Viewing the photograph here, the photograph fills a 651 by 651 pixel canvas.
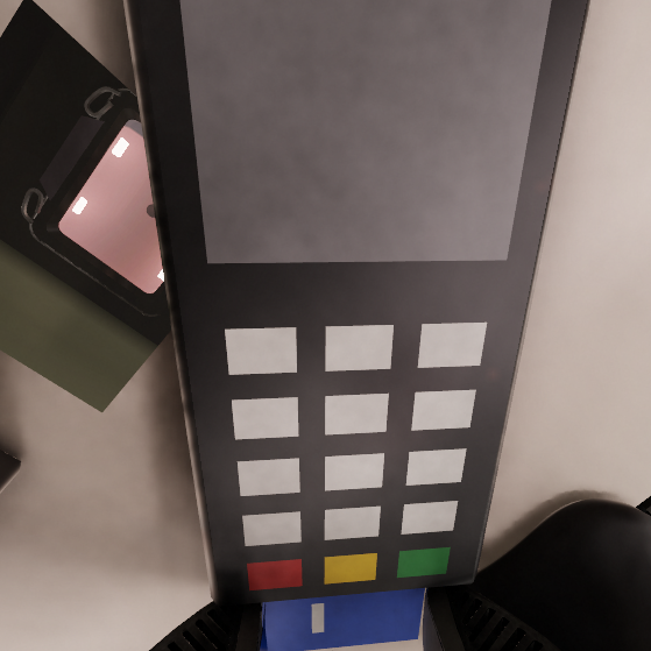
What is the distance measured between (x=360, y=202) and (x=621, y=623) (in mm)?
141

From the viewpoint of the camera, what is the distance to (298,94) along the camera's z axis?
2.81 inches

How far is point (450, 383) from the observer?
92 millimetres

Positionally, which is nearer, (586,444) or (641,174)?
(641,174)

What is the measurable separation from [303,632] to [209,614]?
4.0cm

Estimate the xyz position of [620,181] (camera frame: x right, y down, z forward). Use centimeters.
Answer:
(7.4, -3.6, 10.8)

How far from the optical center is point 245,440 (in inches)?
3.64

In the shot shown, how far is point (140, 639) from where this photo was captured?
0.148 meters

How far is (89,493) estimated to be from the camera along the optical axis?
4.90 inches

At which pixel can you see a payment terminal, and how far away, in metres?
(349, 266), 0.082 metres

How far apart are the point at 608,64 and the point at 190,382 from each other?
0.117 m

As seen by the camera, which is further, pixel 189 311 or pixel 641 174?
pixel 641 174

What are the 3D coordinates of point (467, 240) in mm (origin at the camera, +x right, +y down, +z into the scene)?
(27, -16, 82)

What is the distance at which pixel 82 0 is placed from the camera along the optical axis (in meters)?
0.086

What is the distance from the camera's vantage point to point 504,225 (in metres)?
0.082

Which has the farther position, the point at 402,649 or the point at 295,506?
the point at 402,649

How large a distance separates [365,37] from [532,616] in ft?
0.542

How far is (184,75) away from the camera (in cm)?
6.9
